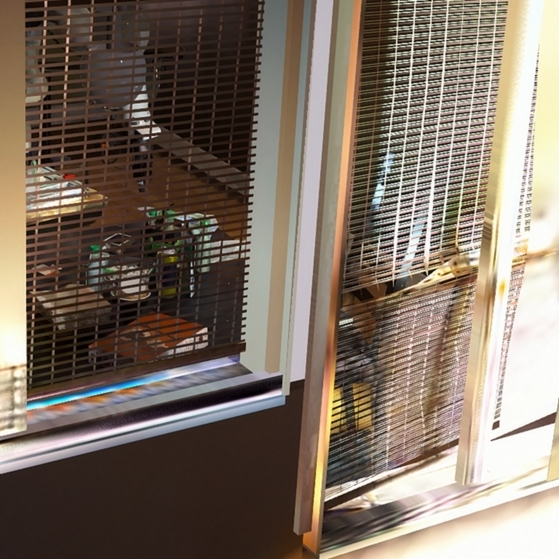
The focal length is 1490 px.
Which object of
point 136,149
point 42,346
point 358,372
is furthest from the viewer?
point 358,372

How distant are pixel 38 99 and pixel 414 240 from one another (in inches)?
50.63

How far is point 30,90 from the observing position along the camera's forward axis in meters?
4.714

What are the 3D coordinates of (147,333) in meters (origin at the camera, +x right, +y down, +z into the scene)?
(-0.358, 0.147, 4.034)

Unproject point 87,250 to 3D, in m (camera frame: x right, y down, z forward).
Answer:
(-0.604, -0.091, 4.682)

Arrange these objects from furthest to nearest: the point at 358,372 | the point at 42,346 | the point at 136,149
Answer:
1. the point at 358,372
2. the point at 136,149
3. the point at 42,346

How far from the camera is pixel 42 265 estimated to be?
4540mm

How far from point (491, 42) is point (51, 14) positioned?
2057mm

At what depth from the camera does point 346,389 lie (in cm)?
517.0

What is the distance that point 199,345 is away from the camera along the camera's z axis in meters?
4.072

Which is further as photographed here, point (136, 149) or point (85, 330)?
point (136, 149)

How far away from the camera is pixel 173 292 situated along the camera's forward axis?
437.9 cm

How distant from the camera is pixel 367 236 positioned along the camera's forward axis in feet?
16.265

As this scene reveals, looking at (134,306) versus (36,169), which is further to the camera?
(36,169)

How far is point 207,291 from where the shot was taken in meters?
4.450

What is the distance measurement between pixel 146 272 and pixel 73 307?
0.399 meters

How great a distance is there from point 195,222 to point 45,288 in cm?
67.5

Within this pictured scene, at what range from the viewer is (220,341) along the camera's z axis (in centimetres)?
413.7

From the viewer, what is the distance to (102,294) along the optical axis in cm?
438.1

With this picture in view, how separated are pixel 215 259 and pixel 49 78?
944mm

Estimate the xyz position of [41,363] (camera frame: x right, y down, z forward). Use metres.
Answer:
(-0.630, 0.223, 3.943)

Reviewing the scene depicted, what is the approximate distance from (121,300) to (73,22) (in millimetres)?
854
